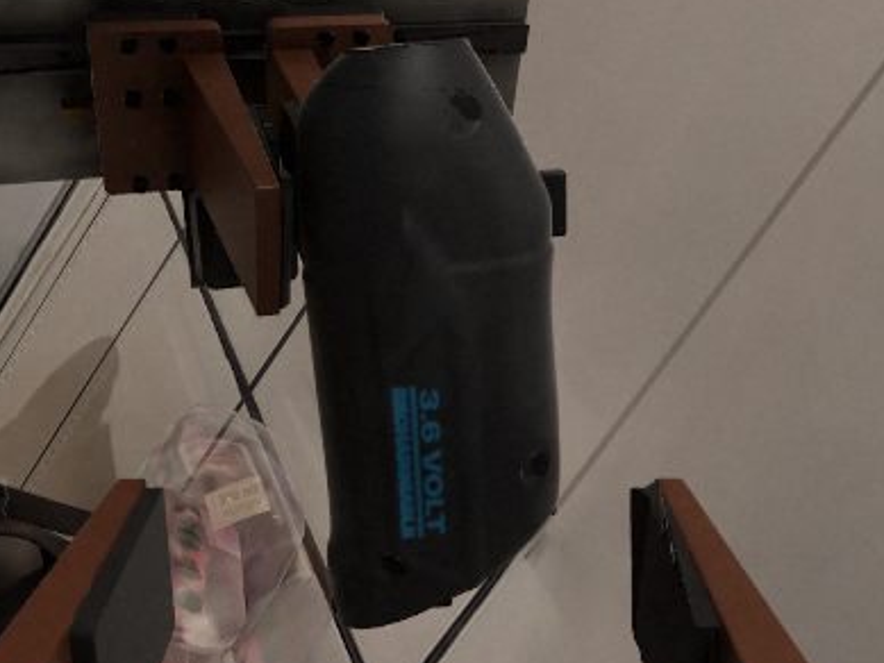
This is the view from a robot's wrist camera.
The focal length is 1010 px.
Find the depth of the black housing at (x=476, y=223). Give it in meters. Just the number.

0.168

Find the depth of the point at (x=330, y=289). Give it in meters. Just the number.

0.174

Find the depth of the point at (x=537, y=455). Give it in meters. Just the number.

0.189

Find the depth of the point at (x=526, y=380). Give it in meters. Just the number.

0.180

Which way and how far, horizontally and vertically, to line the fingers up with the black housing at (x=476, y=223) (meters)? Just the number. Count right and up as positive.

0.012, 0.047

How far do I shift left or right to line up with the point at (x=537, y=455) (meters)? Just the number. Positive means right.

0.025

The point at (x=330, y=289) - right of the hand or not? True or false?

False

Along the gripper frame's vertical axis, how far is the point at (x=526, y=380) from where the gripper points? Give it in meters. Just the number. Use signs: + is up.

0.018

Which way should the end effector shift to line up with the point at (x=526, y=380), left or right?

right

